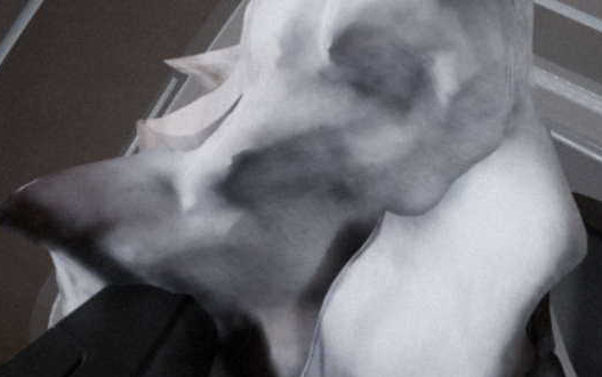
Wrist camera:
viewer distance to the point at column 182, row 61 - 4.0 inches
viewer distance to the point at column 307, row 240 - 3.2 inches
viewer distance to the point at column 516, row 297 - 2.9 inches
viewer distance to the point at column 504, row 25 - 3.0 inches
viewer distance to the point at column 283, row 263 - 3.1 inches
viewer distance to the point at column 528, row 326 - 3.3 inches
